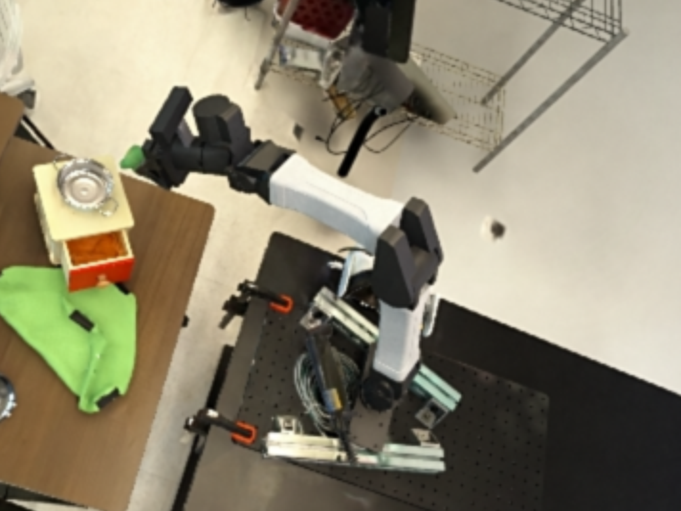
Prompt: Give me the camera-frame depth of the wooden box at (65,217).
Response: 112.5 cm

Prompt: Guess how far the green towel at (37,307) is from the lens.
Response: 114.2 cm

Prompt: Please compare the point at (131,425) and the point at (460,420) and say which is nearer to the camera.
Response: the point at (131,425)

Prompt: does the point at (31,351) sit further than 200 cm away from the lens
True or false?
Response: false

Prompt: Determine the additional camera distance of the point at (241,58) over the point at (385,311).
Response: 148.5 cm

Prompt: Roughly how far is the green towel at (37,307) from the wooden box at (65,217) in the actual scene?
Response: 17.3 cm

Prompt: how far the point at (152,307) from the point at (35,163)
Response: 37.2 cm

